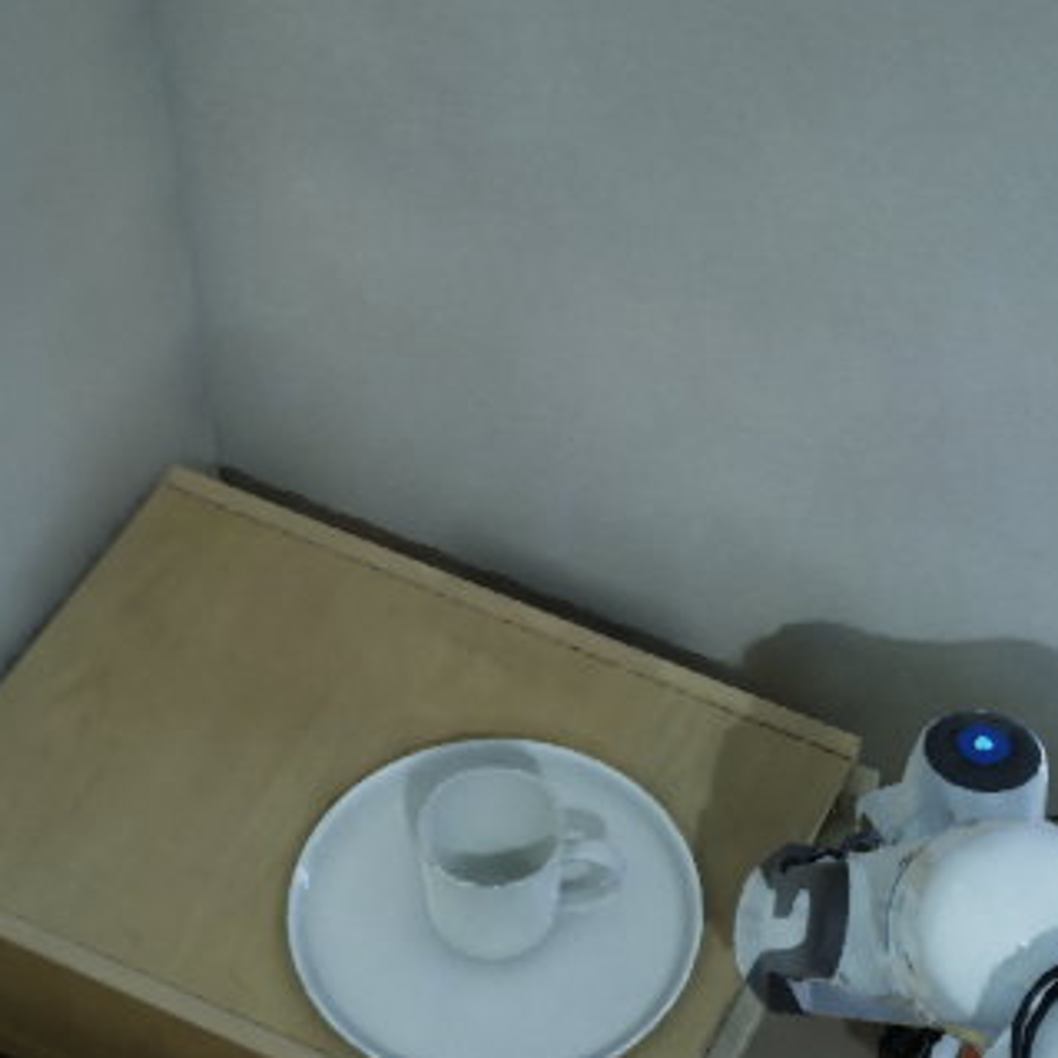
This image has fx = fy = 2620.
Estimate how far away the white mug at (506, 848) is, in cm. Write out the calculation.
True span ~ 11.3 cm
Opposite edges: (463, 772), (550, 927)
Span in pixels = sqrt((550 - 463)**2 + (927 - 772)**2) = 178 px
Distance = focal length * true span / span in pixels = 2620 * 11.3 / 178 = 166.3 cm
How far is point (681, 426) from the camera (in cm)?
178.4
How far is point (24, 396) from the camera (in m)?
1.729
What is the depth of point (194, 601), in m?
1.830
